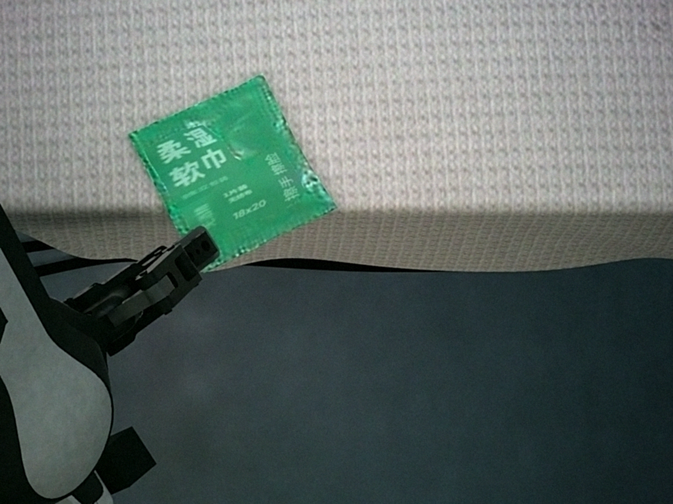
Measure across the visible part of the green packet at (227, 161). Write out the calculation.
Real size ~ 9.6 cm
Edges: (198, 103), (268, 240)
Size in the image = sqrt((268 - 198)**2 + (240 - 103)**2) = 154 px
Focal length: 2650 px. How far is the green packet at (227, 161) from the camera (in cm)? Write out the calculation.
Distance from the camera = focal length * real size / size in the image = 2650 * 9.6 / 154 = 165.2 cm
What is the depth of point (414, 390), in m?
2.348
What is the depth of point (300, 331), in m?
2.349
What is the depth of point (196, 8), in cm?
164.8
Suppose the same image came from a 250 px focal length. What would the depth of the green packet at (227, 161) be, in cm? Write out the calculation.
Distance from the camera = focal length * real size / size in the image = 250 * 9.6 / 154 = 15.6 cm
